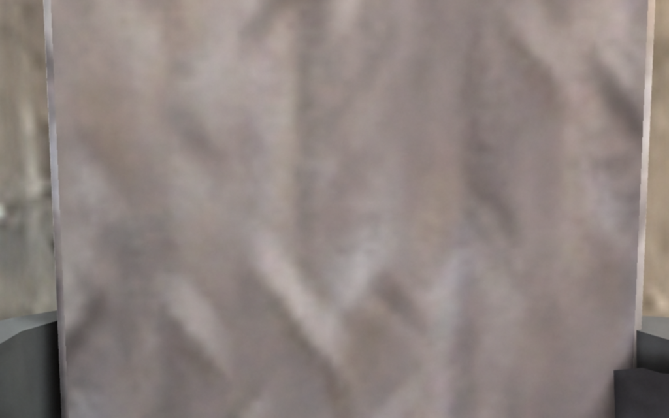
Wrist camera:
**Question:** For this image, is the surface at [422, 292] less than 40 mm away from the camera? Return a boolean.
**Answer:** False

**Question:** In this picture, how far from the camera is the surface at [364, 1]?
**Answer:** 90 mm.

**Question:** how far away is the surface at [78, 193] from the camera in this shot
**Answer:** 93 mm.

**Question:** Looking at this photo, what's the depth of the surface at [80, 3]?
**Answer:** 90 mm.

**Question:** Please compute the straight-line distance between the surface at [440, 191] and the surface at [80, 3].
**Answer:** 46 mm.

